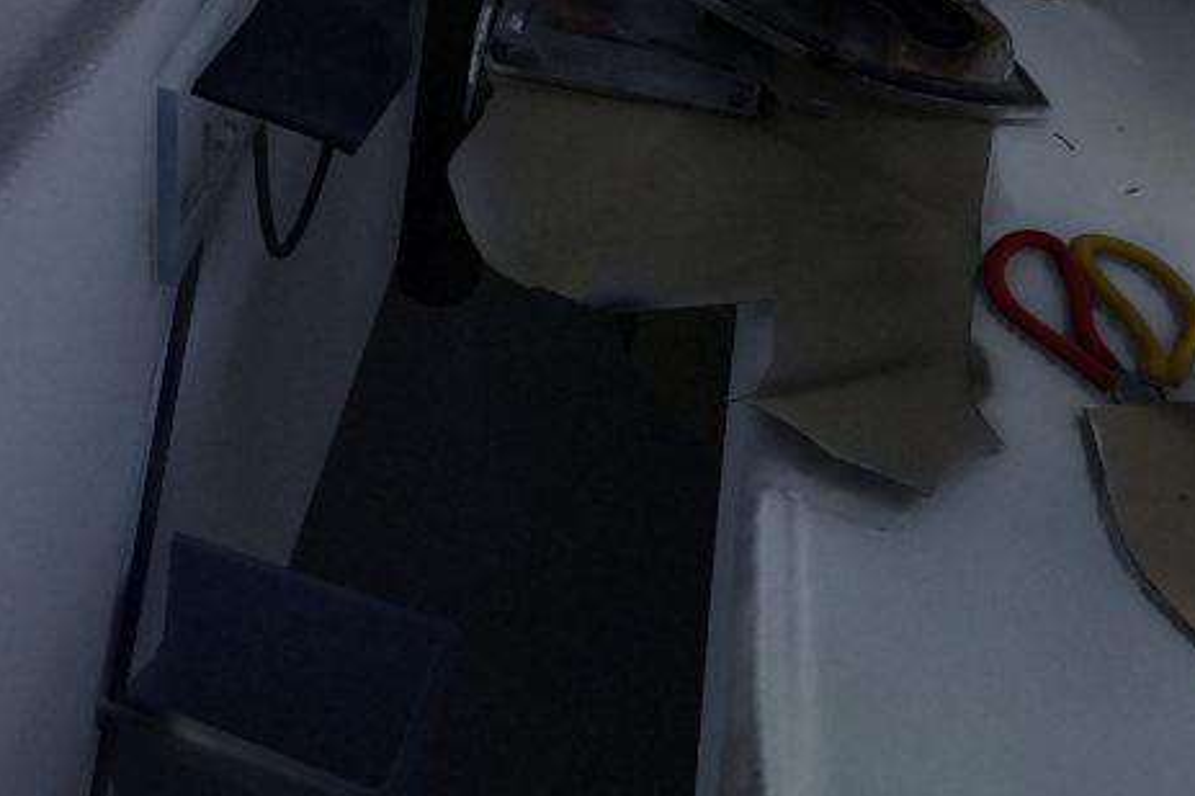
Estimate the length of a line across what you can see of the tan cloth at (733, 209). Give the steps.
Real span: about 28.4 cm
Edge pixels: (487, 100), (972, 315)
Span in the image = sqrt((972 - 487)^2 + (315 - 100)^2) = 531 px
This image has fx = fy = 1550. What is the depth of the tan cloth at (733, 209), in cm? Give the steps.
Depth = focal length * real span / span in the image = 1550 * 28.4 / 531 = 82.9 cm
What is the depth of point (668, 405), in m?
1.513
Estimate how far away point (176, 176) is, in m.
0.775
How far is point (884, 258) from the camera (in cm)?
77.9
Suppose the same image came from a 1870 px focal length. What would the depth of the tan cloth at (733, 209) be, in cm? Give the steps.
Depth = focal length * real span / span in the image = 1870 * 28.4 / 531 = 100.0 cm
